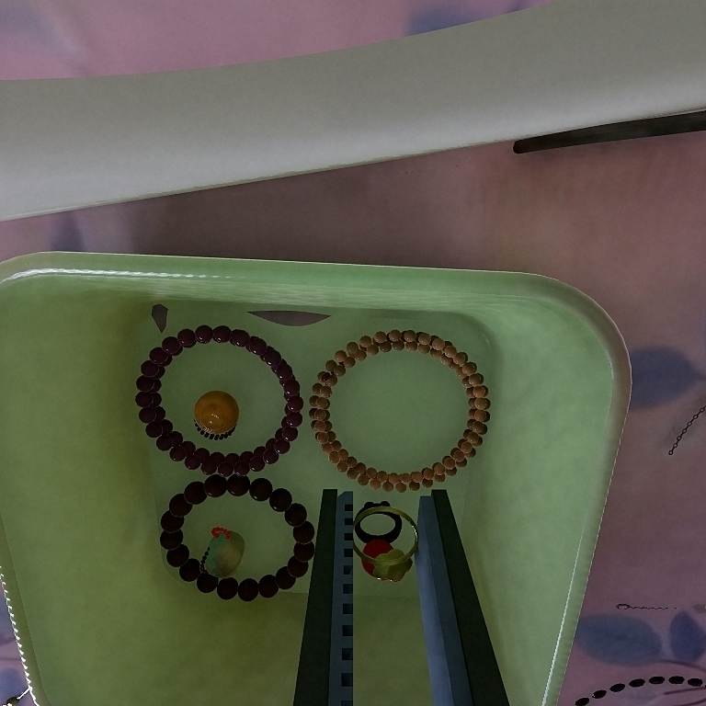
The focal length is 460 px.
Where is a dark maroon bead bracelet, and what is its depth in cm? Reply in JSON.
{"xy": [178, 453], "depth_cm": 16.9}
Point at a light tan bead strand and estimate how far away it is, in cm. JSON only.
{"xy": [316, 424], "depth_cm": 16.6}
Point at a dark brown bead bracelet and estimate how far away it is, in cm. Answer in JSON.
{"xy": [241, 488], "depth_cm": 17.5}
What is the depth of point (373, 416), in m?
0.176
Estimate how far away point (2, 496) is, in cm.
13.3
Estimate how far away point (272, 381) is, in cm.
17.2
